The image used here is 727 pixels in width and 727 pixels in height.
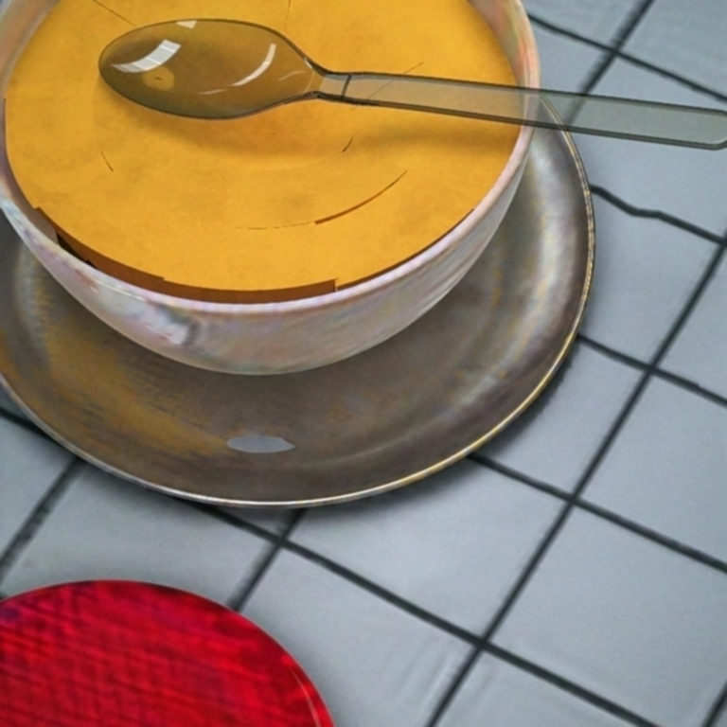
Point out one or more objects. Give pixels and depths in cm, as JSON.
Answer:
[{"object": "spoon", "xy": [211, 77], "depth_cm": 50.4}]

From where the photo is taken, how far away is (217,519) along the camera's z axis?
496 millimetres

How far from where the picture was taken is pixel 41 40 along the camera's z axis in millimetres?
510

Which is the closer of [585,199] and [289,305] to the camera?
[289,305]

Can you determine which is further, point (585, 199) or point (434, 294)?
point (585, 199)

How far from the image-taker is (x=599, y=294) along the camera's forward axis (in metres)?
0.526

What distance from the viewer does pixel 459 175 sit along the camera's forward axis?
480 millimetres

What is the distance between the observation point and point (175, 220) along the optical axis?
0.479 metres

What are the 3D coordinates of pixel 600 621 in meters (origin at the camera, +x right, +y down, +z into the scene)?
(0.048, 0.052, 0.481)

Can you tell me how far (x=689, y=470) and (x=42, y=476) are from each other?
0.447ft

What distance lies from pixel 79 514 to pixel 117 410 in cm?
2.6

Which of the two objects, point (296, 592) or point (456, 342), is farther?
point (456, 342)

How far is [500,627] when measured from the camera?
481 mm

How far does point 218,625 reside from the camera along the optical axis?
1.547 feet

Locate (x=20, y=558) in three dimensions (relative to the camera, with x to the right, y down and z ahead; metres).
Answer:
(-0.071, 0.040, 0.494)

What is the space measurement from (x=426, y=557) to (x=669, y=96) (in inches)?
5.34

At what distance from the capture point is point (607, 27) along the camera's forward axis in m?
0.570

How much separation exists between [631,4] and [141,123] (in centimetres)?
13.9
